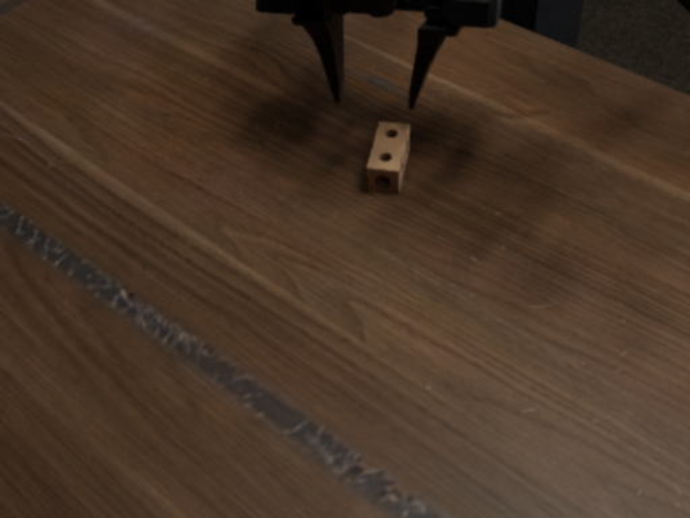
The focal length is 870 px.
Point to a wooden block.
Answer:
[386,174]

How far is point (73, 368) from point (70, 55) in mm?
390

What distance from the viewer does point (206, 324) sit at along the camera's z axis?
2.071 feet

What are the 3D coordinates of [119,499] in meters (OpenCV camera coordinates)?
(-0.140, 0.149, 0.542)

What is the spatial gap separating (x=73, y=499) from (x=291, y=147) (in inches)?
13.73

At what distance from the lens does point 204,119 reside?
79.1 cm

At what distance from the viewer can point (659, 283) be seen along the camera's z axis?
2.079 ft

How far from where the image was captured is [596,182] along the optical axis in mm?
708

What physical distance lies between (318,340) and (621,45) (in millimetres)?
1731

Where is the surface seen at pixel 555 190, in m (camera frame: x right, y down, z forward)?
(0.170, -0.055, 0.704)

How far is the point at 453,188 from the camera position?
28.07 inches

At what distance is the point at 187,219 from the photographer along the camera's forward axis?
27.77 inches

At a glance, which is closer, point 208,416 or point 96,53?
point 208,416

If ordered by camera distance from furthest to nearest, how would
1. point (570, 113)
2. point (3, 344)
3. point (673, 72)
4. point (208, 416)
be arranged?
point (673, 72)
point (570, 113)
point (3, 344)
point (208, 416)

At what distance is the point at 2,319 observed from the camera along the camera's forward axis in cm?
64.5

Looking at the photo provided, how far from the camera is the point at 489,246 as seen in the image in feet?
2.191

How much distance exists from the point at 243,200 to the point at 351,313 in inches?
5.94

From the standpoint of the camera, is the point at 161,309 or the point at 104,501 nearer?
the point at 104,501
